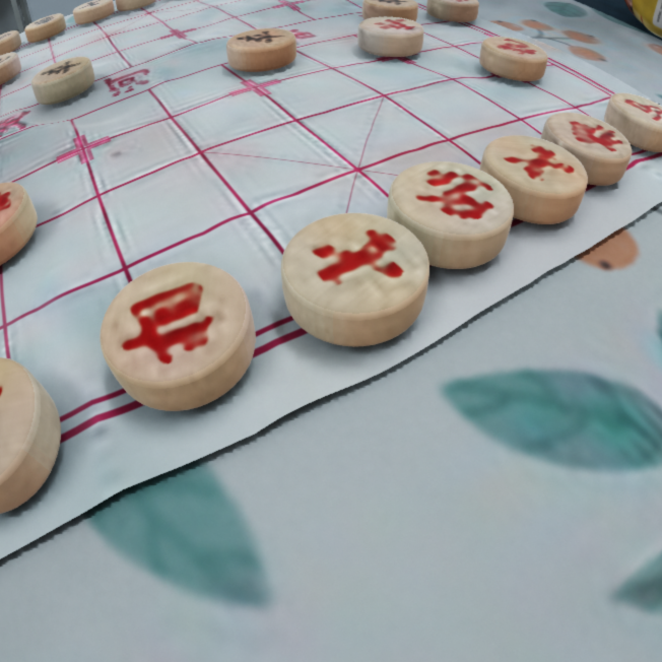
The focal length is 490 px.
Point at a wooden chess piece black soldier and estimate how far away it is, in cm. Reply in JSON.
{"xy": [277, 45], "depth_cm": 14.7}
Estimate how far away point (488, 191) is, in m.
0.093
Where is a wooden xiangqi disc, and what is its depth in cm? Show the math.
Pixel: (367, 287)
Edge pixels: (281, 280), (428, 280)
Apparent span = 428 - 281 = 147 px
Real span ≈ 2.3 cm
Depth = focal length × real span / apparent span = 490 × 2.3 / 147 = 7.7 cm
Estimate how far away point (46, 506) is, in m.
0.061
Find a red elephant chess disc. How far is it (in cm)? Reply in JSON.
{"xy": [166, 318], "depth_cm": 7.1}
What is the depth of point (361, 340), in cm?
7.8
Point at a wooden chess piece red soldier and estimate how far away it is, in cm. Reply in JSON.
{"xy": [380, 35], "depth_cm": 15.6}
